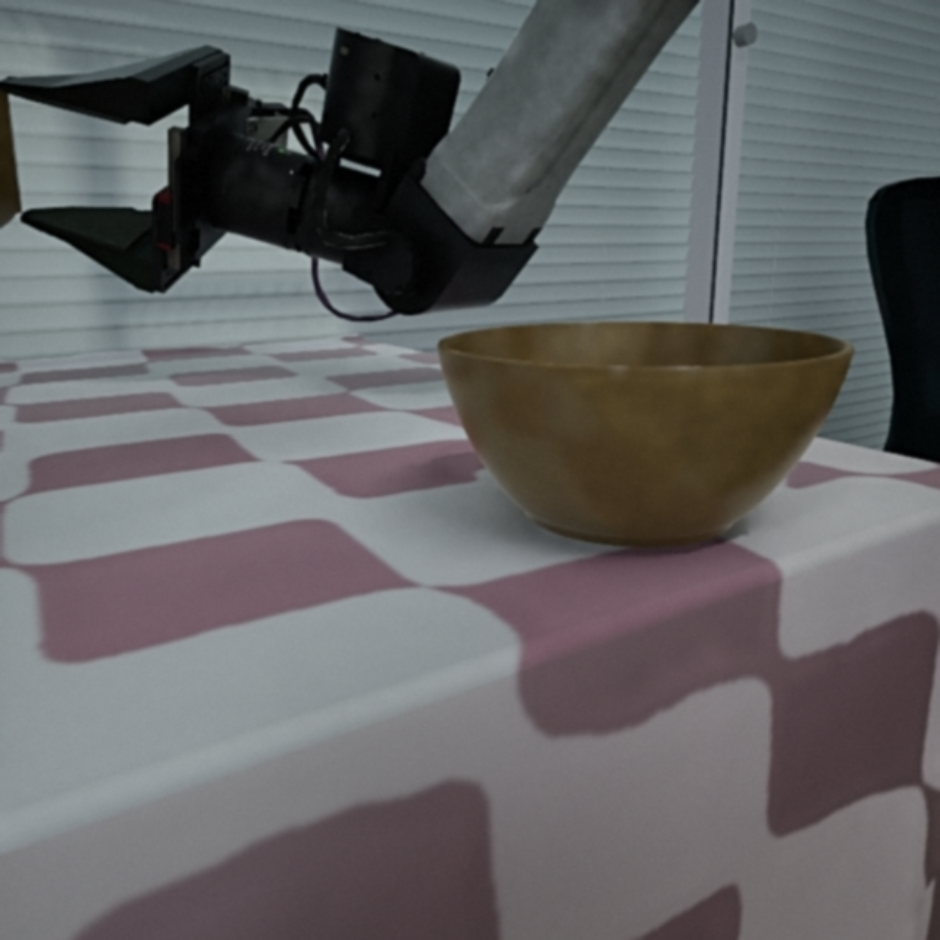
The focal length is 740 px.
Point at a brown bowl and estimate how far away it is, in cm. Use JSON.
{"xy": [595, 414], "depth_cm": 17.6}
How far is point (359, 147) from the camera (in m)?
0.414
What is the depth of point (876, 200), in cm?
110.0
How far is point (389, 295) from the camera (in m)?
0.414
